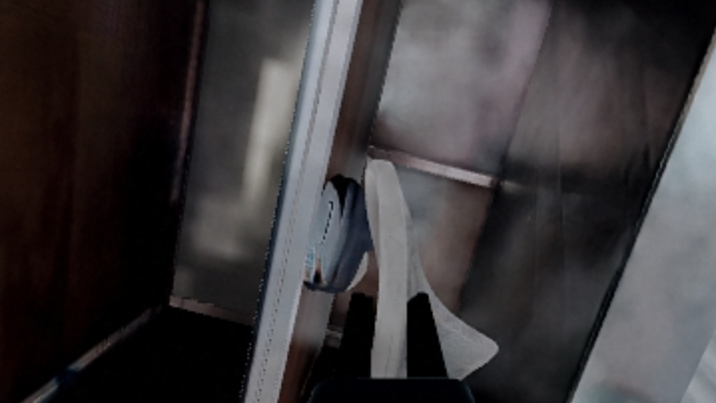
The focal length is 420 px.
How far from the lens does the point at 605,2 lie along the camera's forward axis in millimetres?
441

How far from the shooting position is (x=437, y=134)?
2.340ft

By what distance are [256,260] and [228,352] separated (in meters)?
0.162

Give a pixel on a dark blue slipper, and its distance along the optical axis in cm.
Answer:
[332,264], 34.9 cm

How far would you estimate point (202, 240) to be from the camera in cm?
80.1

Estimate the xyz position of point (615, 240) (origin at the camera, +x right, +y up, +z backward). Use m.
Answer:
(0.196, -0.030, -0.306)

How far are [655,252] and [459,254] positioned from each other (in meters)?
0.473

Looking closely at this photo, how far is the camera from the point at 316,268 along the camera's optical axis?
0.354 metres

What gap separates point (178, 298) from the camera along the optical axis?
827 millimetres

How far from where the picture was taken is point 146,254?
709 millimetres

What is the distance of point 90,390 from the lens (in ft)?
1.971

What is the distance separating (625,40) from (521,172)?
0.246 m

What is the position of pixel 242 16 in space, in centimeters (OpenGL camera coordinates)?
(-18.2, 29.8, -70.7)

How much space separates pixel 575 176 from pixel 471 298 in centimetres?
34.8

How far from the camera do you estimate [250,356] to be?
0.373 metres

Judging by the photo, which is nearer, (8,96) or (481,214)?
(8,96)

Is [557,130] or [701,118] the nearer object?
[701,118]

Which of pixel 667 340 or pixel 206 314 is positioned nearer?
pixel 667 340
